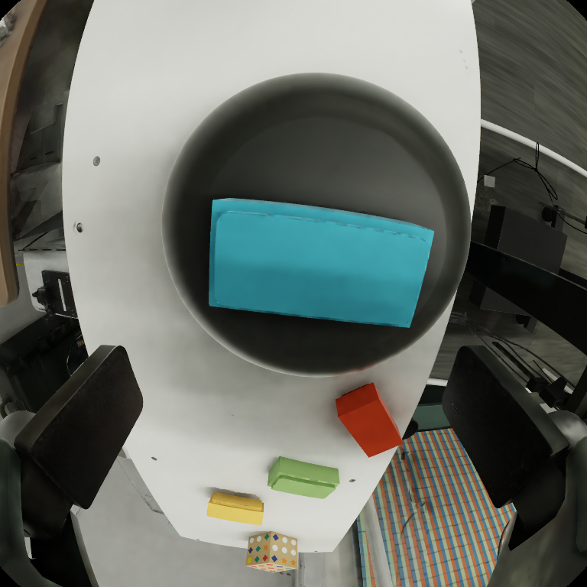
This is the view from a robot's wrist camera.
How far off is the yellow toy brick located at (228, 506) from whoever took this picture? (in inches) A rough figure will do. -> 10 in
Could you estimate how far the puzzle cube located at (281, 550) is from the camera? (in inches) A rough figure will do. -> 11 in
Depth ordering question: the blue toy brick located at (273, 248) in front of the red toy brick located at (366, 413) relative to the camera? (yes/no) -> yes
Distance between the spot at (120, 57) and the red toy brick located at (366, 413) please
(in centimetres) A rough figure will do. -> 31 cm
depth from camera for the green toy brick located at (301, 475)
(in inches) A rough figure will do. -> 9 in
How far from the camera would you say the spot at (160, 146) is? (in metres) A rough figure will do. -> 0.14 m
